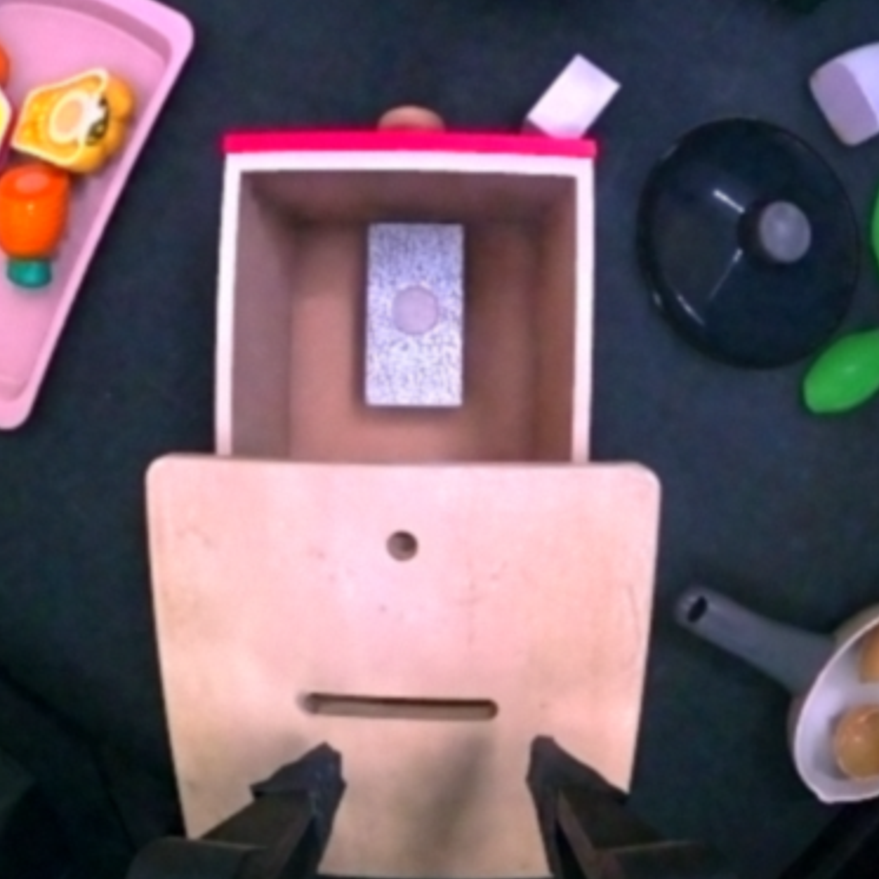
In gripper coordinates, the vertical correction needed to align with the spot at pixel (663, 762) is 10.7 centimeters down.
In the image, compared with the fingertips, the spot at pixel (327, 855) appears lower.
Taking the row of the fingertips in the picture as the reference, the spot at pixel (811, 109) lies above it.
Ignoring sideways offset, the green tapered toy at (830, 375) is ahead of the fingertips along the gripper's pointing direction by 13.1 centimeters.
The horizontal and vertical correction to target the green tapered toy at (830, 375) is 18.1 centimeters right and 9.2 centimeters up.
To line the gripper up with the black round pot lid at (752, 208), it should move 13.7 centimeters right and 16.6 centimeters up.
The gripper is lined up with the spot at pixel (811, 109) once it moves 18.4 centimeters right and 22.3 centimeters up.
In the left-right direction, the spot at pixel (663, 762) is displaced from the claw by 11.3 centimeters right.
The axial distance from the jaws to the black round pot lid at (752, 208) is 12.4 centimeters.
